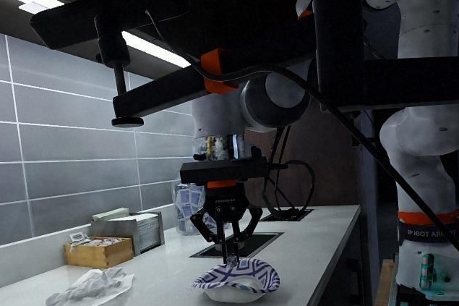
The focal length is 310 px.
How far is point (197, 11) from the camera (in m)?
1.041
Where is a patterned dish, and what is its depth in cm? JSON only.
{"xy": [262, 280], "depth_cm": 59.5}
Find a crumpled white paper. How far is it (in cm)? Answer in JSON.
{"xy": [94, 293], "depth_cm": 62.4}
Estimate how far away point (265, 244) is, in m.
0.927
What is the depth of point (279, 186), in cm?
163.9
